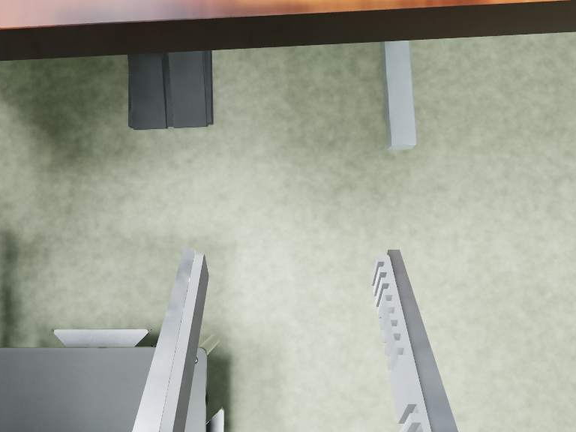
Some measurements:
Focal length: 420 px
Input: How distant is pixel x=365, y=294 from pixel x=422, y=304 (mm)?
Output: ~136 millimetres
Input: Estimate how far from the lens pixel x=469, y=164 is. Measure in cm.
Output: ~102.7 centimetres
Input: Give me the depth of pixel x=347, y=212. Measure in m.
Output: ~1.016 metres
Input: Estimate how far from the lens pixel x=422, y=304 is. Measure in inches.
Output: ~39.0 inches
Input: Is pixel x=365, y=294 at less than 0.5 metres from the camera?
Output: no
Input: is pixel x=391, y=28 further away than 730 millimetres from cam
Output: no
